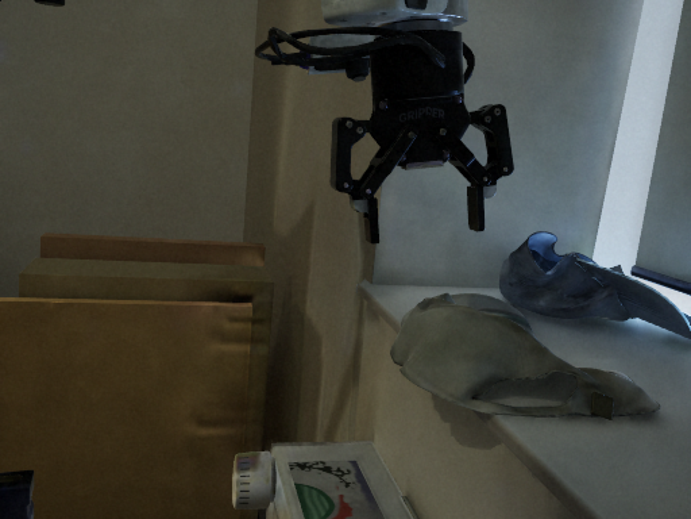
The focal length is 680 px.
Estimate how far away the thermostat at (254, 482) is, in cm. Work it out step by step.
Physical size ≈ 6.0 cm
Edge pixels: (254, 451), (254, 509)
Size in the image = 509 − 451 = 58 px
Depth = focal length × physical size ÷ size in the image = 680 × 6.0 ÷ 58 = 70.3 cm
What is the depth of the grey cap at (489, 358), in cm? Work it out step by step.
Physical size ≈ 19.2 cm
Edge pixels: (403, 315), (612, 419)
Size in the image = √((612 − 403)² + (419 − 315)²) = 233 px
Depth = focal length × physical size ÷ size in the image = 680 × 19.2 ÷ 233 = 56.0 cm
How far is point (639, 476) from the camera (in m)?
0.411
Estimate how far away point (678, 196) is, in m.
0.849
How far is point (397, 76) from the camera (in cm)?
52.0
